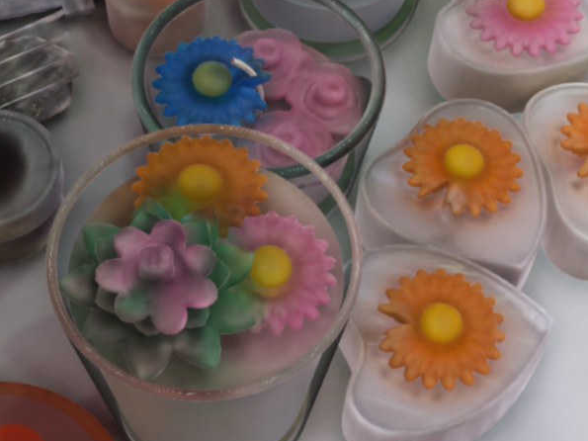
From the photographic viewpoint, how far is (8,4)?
1.081 ft

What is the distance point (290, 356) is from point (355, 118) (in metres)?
0.08

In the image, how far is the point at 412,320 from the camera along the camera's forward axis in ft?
0.88

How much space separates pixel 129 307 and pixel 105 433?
6.0 cm

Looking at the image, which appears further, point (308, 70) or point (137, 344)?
point (308, 70)

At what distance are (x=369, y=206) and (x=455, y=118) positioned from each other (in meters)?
0.03

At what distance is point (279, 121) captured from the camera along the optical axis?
0.29 m

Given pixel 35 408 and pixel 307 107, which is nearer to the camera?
pixel 35 408

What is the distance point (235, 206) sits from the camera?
0.755ft

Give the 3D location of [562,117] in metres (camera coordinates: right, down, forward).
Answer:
(0.065, -0.025, 0.302)

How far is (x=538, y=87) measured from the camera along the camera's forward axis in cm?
31.4

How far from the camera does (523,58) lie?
311mm

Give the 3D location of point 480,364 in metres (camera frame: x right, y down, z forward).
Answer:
(0.040, 0.030, 0.263)

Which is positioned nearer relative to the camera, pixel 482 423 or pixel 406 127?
pixel 482 423

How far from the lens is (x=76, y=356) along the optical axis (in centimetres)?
28.4

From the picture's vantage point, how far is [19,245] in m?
0.29

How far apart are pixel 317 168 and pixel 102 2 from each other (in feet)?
0.43
